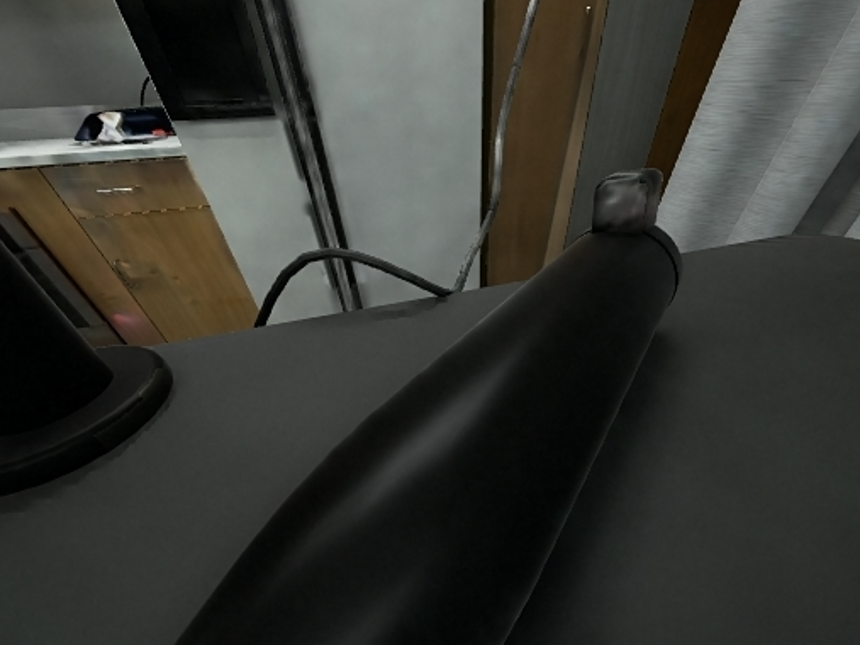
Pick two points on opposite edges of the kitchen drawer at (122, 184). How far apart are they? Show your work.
Physical size: about 16.0 cm
Opposite edges: (121, 161), (125, 213)
Apparent size = sqrt((125 - 121)^2 + (213 - 161)^2) = 52 px
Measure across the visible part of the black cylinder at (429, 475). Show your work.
Physical size: about 3.4 cm
Opposite edges: (359, 423), (546, 563)
Apparent size = sqrt((546 - 359)^2 + (563 - 423)^2) = 234 px
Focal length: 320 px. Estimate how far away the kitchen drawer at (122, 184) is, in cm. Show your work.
Depth = focal length * physical size / apparent size = 320 * 16.0 / 52 = 98.5 cm
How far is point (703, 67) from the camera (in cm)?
113.5
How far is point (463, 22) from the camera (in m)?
0.829
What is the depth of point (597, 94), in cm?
111.6
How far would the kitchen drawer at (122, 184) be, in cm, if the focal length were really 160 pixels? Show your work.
Depth = focal length * physical size / apparent size = 160 * 16.0 / 52 = 49.2 cm
